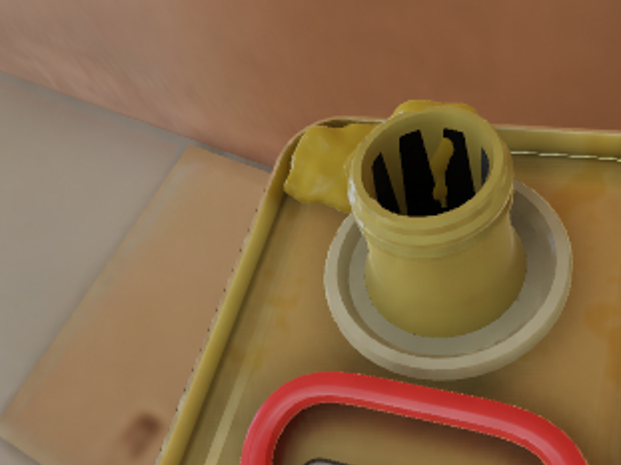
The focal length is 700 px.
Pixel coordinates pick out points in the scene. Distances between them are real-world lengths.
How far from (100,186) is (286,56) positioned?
22.4 cm

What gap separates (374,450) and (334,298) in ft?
0.108

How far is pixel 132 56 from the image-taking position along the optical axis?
1.635 ft

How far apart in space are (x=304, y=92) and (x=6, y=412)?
11.05 inches

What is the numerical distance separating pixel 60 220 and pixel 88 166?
5.2 centimetres

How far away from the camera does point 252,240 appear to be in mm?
157

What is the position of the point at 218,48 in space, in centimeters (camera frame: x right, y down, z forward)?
(-5.4, -10.6, 42.9)

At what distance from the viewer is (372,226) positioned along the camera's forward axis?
118 millimetres

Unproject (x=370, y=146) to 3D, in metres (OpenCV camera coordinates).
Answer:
(0.010, -0.014, 0.125)

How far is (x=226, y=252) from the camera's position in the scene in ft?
1.562

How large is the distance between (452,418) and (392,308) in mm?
27

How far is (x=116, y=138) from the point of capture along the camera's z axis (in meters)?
0.577

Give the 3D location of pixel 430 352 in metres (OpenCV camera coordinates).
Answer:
(0.023, 0.024, 0.135)

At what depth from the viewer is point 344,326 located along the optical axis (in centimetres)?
14.0

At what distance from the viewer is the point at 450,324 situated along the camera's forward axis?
134 millimetres

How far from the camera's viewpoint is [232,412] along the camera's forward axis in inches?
5.49

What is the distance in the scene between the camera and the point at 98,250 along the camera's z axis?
1.689 ft
